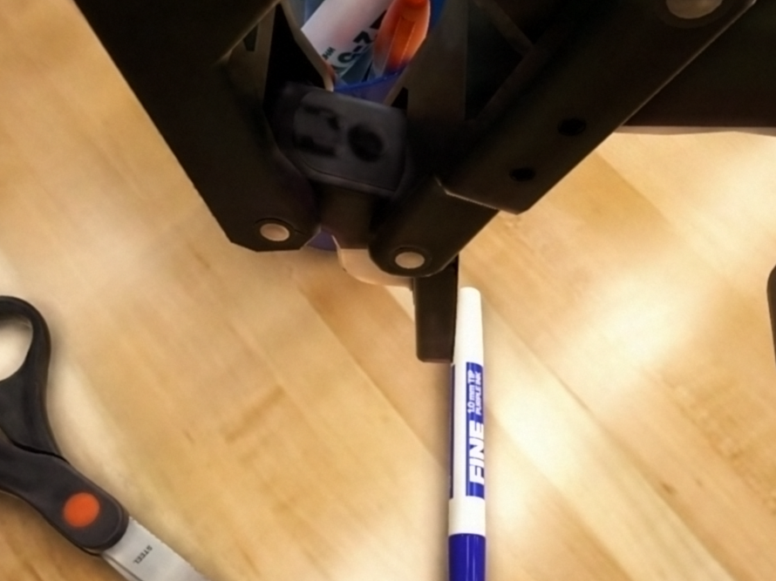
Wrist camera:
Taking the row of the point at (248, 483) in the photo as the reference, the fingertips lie above it.
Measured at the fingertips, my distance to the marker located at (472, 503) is 4 in.
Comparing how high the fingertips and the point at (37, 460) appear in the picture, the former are higher.
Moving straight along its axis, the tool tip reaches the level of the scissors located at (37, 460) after 4 in.
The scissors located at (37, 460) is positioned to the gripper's left.
